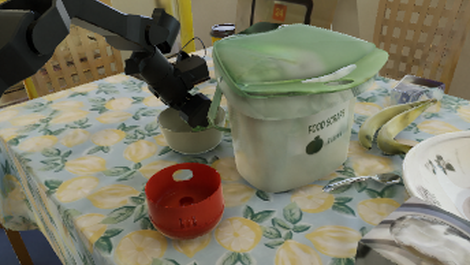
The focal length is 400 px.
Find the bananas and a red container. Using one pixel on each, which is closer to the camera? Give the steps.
Bananas: at (399, 115), depth ≈ 85.4 cm
Red container: at (181, 198), depth ≈ 69.2 cm
Depths: 69.2 < 85.4
Answer: red container
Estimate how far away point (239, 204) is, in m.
0.70
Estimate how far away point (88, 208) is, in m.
0.71
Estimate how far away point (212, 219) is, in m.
0.62
